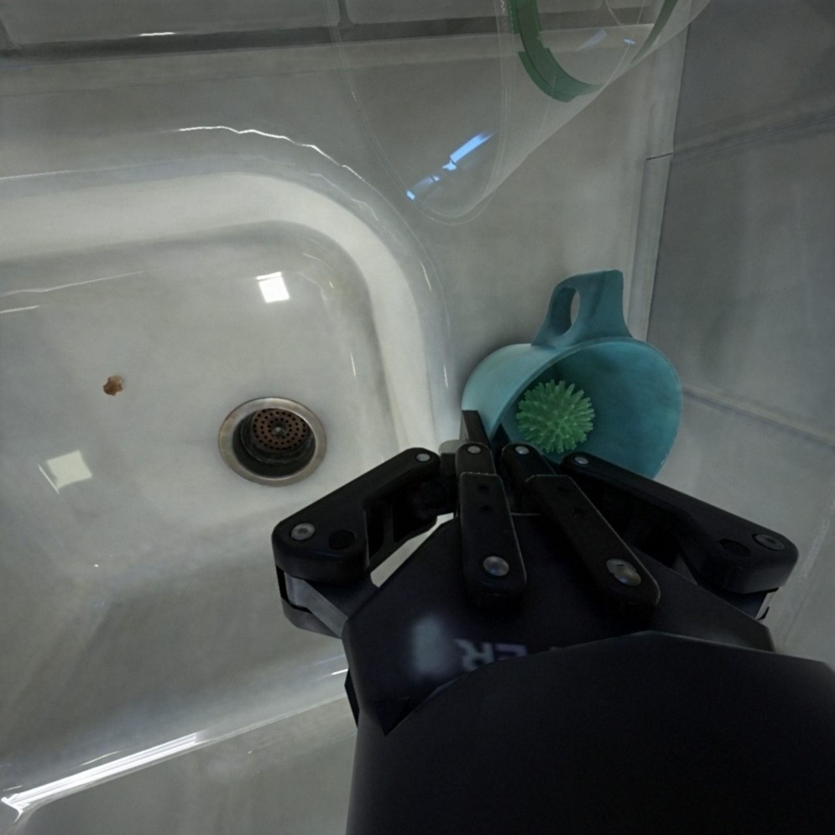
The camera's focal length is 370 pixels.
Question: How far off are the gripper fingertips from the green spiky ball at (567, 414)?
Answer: 5.4 cm, roughly.

